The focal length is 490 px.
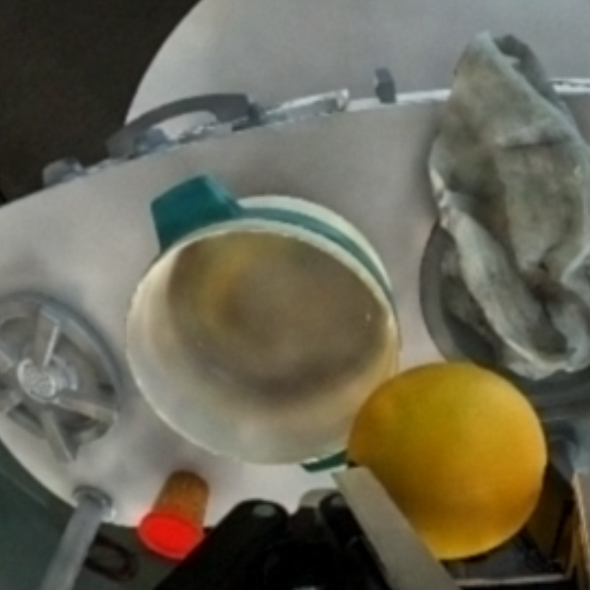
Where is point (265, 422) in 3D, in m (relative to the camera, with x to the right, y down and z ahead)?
(-0.017, 0.069, 0.259)

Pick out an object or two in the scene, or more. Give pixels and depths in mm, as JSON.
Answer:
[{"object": "orange container", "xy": [191, 490], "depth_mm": 345}, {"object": "white pot", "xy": [241, 289], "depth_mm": 259}, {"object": "white grey cloth", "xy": [518, 149], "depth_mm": 217}]

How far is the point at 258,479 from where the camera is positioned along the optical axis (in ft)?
1.175

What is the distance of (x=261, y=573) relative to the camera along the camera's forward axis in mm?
101

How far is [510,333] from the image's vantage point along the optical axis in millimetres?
247

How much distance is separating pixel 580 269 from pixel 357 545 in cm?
20.8

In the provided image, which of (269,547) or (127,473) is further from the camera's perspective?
(127,473)

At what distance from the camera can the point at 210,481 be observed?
1.200ft

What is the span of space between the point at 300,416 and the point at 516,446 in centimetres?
15.6

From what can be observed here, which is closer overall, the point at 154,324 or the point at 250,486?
the point at 154,324

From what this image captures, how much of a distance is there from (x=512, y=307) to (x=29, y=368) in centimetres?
32.2

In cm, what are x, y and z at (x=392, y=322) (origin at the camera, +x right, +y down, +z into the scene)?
(3.8, 1.1, 19.1)

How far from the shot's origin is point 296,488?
358mm

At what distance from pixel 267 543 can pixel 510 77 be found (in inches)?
8.54

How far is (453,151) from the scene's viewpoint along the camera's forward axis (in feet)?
0.771

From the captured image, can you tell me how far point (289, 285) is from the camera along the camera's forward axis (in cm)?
25.4

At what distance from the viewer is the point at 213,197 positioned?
0.622 ft
